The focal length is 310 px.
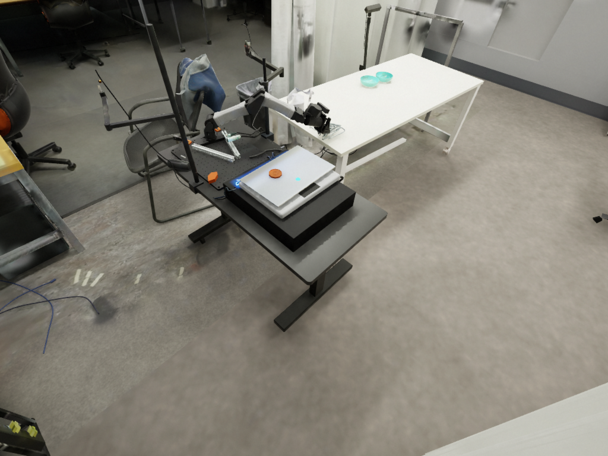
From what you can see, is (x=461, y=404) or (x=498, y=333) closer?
(x=461, y=404)

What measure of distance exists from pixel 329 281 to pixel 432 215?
117.4cm

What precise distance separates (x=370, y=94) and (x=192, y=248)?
1.764 metres

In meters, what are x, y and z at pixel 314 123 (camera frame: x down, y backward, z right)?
(-0.601, -1.793, 0.060)

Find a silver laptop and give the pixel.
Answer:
[276, 195]

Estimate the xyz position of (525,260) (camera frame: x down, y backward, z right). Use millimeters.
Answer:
(245, -2321, 1647)

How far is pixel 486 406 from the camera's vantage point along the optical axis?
165.2 centimetres

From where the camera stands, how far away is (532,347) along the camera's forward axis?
187.8cm

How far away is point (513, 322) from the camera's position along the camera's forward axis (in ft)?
6.511

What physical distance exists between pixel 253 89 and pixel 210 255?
1739 mm

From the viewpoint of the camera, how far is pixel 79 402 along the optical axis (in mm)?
1576

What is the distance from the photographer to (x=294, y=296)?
203.3 centimetres

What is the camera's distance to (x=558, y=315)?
2031 mm

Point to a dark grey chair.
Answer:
[136,150]

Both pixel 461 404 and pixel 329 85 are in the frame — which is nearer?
pixel 461 404

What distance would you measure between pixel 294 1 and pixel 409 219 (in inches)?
71.65

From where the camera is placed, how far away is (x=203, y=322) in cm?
188.7

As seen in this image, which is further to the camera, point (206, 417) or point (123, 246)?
point (123, 246)

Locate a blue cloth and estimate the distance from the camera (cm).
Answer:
(197, 81), 192.4 cm

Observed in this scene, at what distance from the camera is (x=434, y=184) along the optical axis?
2867 mm
